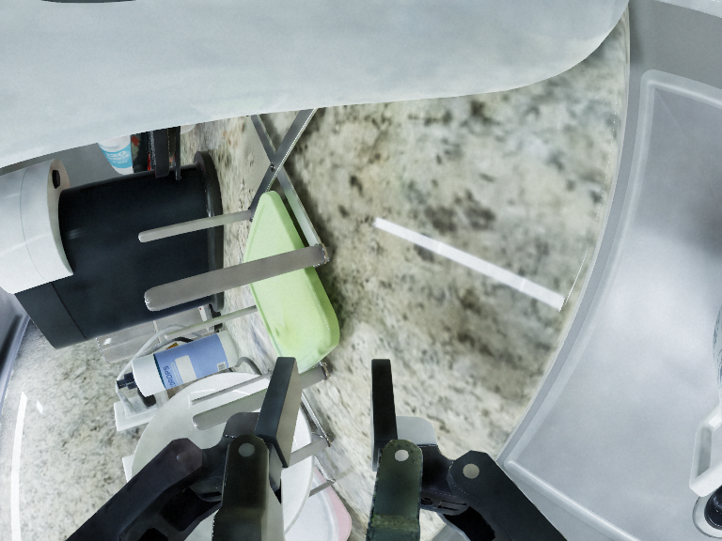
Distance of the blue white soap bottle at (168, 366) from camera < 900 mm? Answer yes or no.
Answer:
yes
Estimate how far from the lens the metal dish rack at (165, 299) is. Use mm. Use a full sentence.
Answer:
From the lens, the metal dish rack at (165, 299) is about 117 mm away.
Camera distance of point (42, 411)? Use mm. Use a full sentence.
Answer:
The distance from the camera to point (42, 411) is 341 mm.
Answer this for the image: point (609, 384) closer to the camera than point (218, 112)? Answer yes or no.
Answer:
no
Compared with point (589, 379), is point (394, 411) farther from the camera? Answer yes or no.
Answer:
no
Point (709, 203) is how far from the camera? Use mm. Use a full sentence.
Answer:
Relative to the camera, point (709, 203) sits at a depth of 108 mm.
